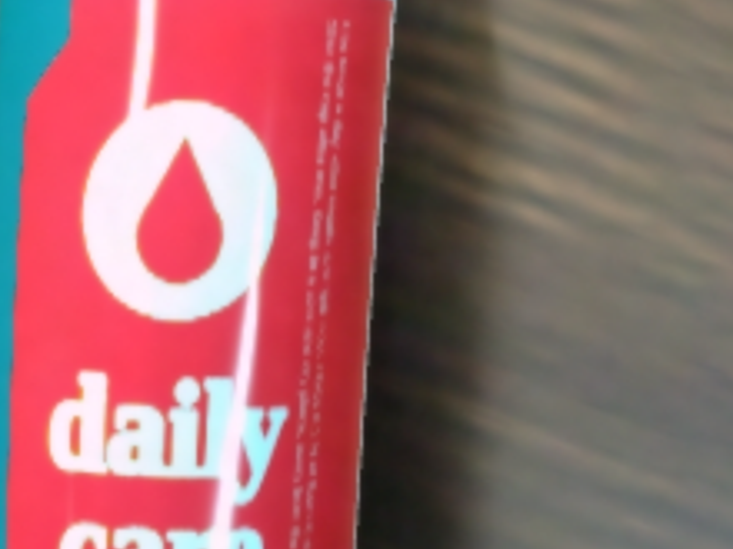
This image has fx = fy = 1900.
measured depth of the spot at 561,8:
11.4 centimetres
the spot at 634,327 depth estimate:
11.6 centimetres
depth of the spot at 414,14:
11.3 centimetres
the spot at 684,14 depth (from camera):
11.5 centimetres
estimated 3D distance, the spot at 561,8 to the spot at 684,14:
0.7 centimetres
